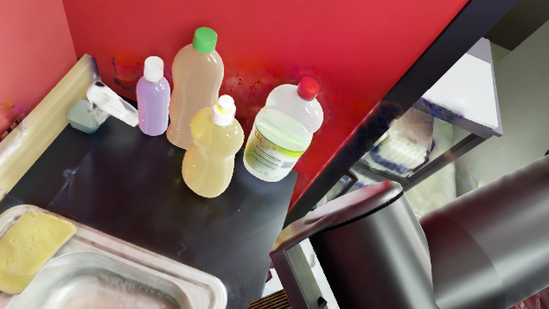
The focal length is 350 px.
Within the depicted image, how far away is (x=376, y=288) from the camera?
21.8 cm

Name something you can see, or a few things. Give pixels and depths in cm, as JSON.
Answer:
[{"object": "yellow dish soap bottle", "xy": [220, 146], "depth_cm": 49.3}, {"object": "yellow sponge", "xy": [44, 229], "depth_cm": 52.3}, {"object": "purple bottle", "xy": [155, 108], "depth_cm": 60.2}]

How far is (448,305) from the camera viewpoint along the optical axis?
8.66 inches

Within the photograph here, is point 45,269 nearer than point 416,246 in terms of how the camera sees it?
No

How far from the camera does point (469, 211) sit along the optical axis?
0.246 m

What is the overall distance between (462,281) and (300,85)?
1.113 feet

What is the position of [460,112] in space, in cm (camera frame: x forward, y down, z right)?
(117.4, -14.6, 62.7)

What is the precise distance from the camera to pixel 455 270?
22.4cm

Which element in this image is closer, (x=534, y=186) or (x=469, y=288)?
(x=469, y=288)

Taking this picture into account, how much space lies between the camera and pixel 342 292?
0.233 meters

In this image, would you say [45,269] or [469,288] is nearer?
[469,288]

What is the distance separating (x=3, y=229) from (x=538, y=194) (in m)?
0.671

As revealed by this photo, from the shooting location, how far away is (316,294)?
268 mm

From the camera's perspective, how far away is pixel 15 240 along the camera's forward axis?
511 mm

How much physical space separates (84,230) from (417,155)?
1311mm

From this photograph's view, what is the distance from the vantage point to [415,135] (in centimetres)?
149.5

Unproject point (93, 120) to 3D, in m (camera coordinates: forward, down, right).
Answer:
(0.625, -0.063, -0.331)

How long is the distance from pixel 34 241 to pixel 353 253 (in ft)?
1.652
